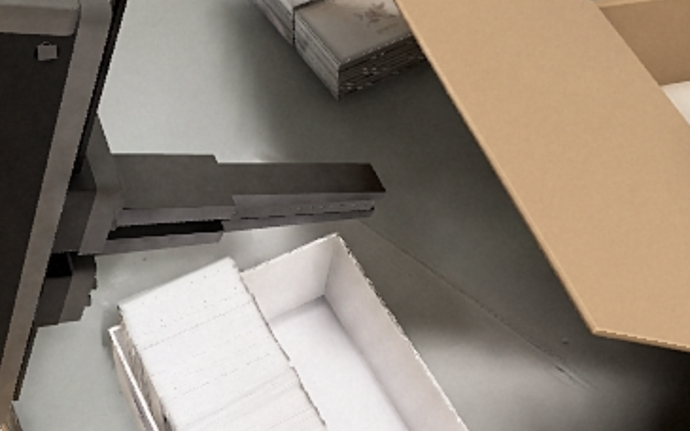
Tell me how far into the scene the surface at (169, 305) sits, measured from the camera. Depth: 33.1 centimeters.
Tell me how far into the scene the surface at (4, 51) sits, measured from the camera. Depth: 14.2 centimeters.
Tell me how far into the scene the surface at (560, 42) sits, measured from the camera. Depth: 37.0 centimeters.
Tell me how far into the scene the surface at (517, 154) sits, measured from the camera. Depth: 24.4 centimeters.
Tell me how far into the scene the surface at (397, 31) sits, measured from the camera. Depth: 52.6 centimeters.
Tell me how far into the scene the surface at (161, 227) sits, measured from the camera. Depth: 22.7 centimeters.
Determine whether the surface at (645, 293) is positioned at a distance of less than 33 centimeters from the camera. Yes.
